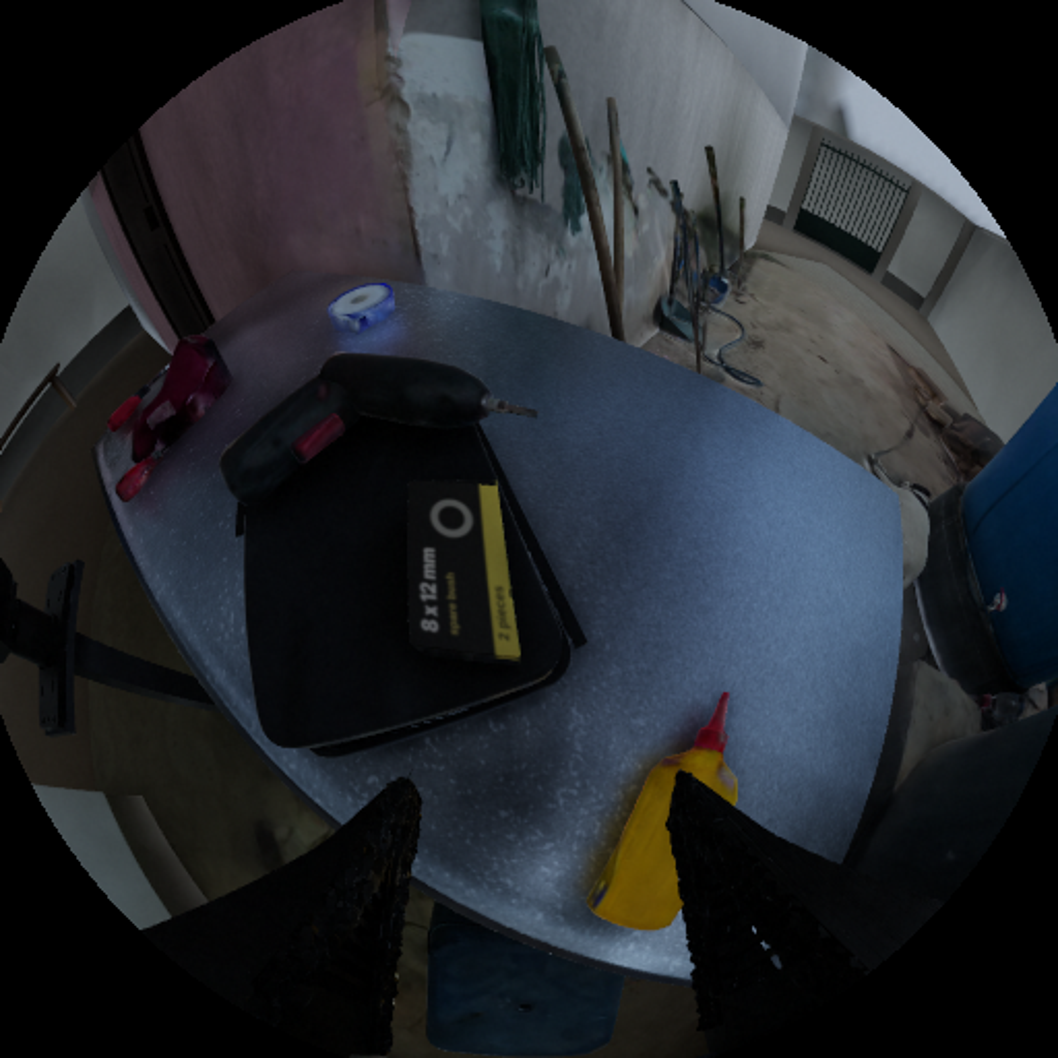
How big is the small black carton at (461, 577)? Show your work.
Real size: about 8.8 cm
Edge pixels: (457, 479), (465, 661)
Size in pixels = sqrt((465 - 457)^2 + (661 - 479)^2) = 182 px
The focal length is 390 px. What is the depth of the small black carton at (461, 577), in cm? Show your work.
Distance from the camera = focal length * real size / size in pixels = 390 * 8.8 / 182 = 18.9 cm
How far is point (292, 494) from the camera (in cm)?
21.7
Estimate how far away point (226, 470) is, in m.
0.19
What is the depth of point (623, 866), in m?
0.15
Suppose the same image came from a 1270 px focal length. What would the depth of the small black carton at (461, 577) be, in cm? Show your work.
Distance from the camera = focal length * real size / size in pixels = 1270 * 8.8 / 182 = 61.4 cm
